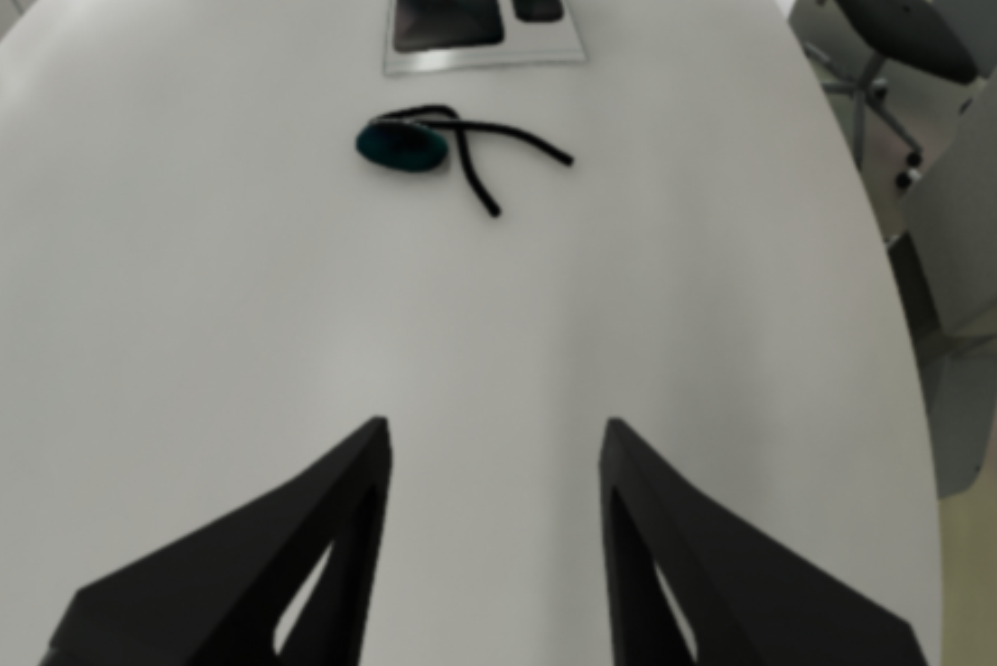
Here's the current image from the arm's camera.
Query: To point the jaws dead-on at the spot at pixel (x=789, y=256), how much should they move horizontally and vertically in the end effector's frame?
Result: Right: 18.9 cm and down: 5.0 cm.
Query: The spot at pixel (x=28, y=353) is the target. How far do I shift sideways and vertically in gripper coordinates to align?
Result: Left: 36.9 cm and down: 8.7 cm.
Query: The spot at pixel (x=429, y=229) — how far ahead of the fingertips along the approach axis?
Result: 22.2 cm.
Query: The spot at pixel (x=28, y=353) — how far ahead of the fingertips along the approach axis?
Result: 13.1 cm.
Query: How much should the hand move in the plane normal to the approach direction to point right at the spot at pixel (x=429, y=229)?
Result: Left: 5.3 cm and down: 3.6 cm.
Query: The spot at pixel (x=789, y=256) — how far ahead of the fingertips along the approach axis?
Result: 21.7 cm.
